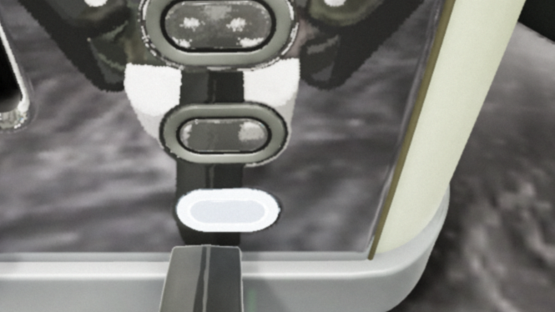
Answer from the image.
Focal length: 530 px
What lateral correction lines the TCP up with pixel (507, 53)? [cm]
I'd say 9.8 cm right.

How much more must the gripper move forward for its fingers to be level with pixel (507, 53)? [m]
Pixel (507, 53): 0.108 m.

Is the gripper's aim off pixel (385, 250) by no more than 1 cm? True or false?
False.

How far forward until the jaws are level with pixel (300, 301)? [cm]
0.6 cm or so.

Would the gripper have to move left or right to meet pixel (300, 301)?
Going by the photo, right.

